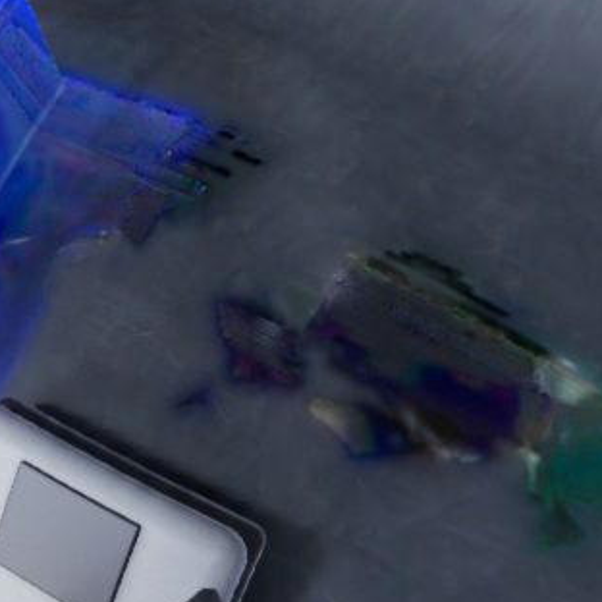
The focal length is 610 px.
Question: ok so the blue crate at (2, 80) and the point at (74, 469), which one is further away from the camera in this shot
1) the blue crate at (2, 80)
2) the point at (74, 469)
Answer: 1

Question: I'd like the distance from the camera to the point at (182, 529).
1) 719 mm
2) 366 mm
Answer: 1

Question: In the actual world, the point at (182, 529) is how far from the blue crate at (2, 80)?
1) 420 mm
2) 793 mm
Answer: 2

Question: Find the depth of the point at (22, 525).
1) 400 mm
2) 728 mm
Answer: 2

